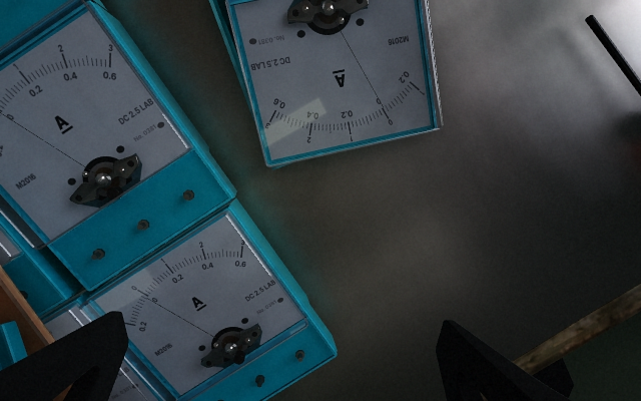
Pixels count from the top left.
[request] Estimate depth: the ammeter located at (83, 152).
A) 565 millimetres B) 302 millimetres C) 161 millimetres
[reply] C) 161 millimetres
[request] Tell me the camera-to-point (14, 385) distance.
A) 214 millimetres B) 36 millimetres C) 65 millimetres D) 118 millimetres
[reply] C) 65 millimetres
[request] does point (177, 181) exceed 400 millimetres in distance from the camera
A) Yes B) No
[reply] B) No
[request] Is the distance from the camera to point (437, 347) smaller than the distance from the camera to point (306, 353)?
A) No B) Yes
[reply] B) Yes
